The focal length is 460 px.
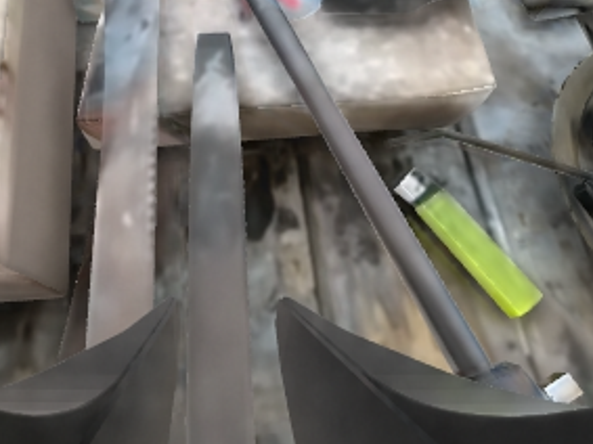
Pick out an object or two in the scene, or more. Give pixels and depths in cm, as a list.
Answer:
- flat steel bar (135,260): 16.2 cm
- grey flat metal file (218,197): 17.6 cm

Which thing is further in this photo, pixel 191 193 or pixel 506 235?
pixel 506 235

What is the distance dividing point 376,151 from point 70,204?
16.7cm

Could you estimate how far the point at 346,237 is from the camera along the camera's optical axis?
0.817 feet

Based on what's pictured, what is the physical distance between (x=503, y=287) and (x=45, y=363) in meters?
0.215

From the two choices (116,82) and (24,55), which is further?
(116,82)

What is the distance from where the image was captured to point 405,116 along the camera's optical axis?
24.0cm

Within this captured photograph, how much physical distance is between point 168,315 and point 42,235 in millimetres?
108

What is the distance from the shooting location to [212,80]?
19.3cm

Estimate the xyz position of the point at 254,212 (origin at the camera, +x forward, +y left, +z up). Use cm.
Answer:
(24.3, 2.4, 0.6)

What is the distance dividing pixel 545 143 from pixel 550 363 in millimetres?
119

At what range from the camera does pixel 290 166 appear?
254 millimetres

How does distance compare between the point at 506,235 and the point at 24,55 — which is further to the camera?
the point at 506,235

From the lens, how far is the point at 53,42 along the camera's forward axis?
0.197 metres

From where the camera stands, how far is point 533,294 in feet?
0.810

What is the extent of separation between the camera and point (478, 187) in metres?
0.273

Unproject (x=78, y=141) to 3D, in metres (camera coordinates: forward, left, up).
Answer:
(0.233, 0.120, 0.045)

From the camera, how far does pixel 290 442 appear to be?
0.710ft
